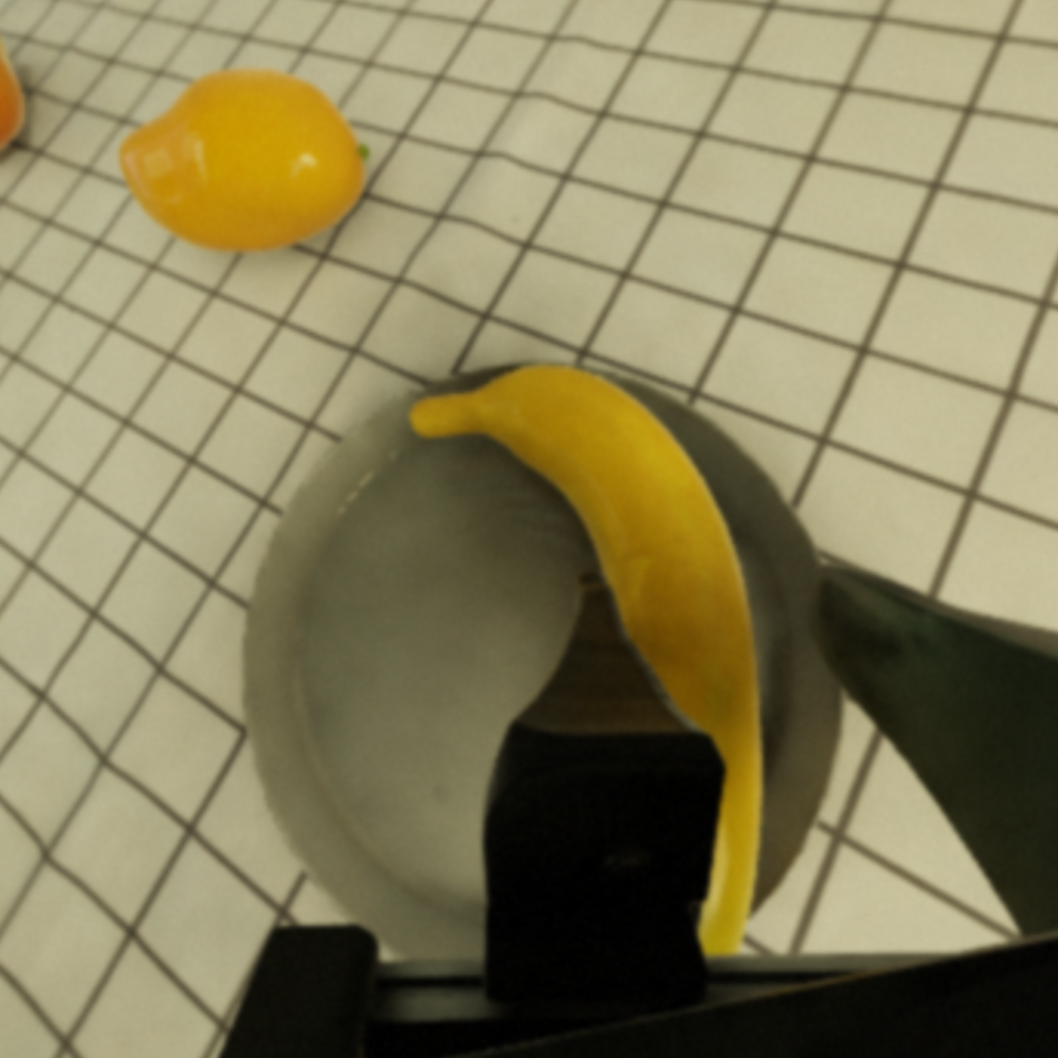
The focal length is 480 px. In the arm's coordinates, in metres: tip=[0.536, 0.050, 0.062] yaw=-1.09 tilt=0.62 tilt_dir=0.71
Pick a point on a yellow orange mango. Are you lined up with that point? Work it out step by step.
Yellow orange mango: pixel (272, 143)
Where the gripper would land if lowered vertically: (679, 606)
Gap right in the image ≈ -0.143 m
Gap up in the image ≈ 0.185 m
Image right, in the arm's axes = (cos(yaw), sin(yaw)) = (cos(-1.09), sin(-1.09)) = (0.462, -0.887)
Image up, in the arm's axes = (-sin(yaw), cos(yaw)) = (0.887, 0.462)
Move = gap right × image right + gap up × image up = -0.143 × (0.462, -0.887) + 0.185 × (0.887, 0.462) = (0.098, 0.212) m
Goal = tip + move = (0.536, 0.050) + (0.098, 0.212) = (0.634, 0.262) m
Length of the move = √(0.098² + 0.212²) = 0.234 m
Lined up (within 0.02 m)? 0.234 ≥ 0.02, so no
